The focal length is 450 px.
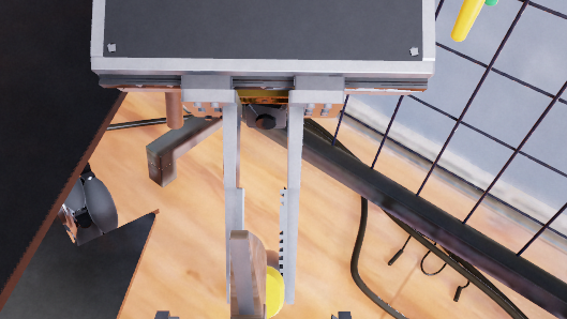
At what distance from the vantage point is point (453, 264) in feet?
2.035

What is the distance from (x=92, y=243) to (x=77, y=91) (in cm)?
18.5

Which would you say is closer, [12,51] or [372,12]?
[372,12]

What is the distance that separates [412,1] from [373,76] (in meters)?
0.039

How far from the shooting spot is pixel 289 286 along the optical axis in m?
0.212

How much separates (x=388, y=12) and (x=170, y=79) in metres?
0.108

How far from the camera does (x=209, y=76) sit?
0.209 m

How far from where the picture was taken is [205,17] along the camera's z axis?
0.209m

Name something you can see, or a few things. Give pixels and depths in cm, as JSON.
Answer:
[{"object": "black wire grid rack", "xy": [423, 212], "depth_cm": 56.7}]

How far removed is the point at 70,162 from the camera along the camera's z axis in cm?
24.6

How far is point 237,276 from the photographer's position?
0.405 feet

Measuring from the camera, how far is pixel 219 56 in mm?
207

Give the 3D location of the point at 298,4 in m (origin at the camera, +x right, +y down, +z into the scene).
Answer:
(0.007, -0.072, 0.210)

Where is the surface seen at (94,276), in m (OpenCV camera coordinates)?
(-0.168, 0.105, 0.395)

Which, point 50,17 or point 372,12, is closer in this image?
point 372,12

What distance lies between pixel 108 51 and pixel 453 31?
0.303 meters

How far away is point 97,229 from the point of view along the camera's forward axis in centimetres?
45.4

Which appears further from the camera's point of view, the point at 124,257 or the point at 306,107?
the point at 124,257
